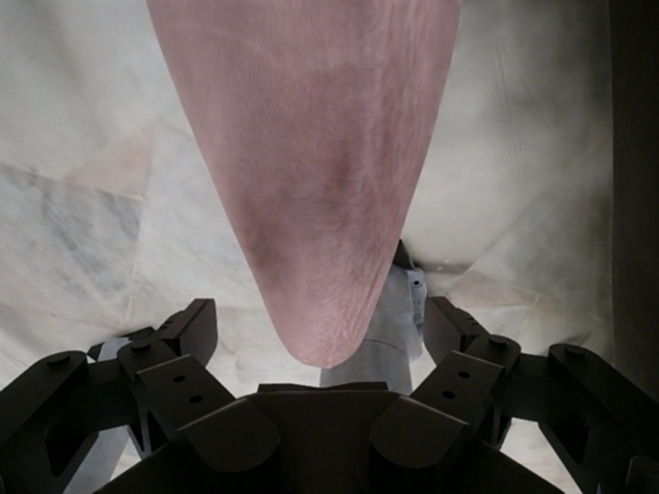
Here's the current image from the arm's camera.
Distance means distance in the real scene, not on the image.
Give me the direct distance from the point at [488, 427] to the point at [426, 381].
2.1 cm
How far is the point at [99, 41] from me, looking through this camera?
A) 38.3 cm
B) 21.2 cm
A)
distance from camera to the point at [73, 288]?
A) 30.1 cm
B) 62.9 cm
C) 131.6 cm
D) 275.3 cm
B)
does the camera sit more than 25 cm from the point at [565, 128]
A) Yes
B) No
A)
Is it the point at [426, 381] or the point at [523, 295] that's farther from the camera?
A) the point at [426, 381]
B) the point at [523, 295]
B)
Can you see whether the point at [488, 427] or the point at [429, 280] is farther from the camera?
A) the point at [429, 280]
B) the point at [488, 427]
A)
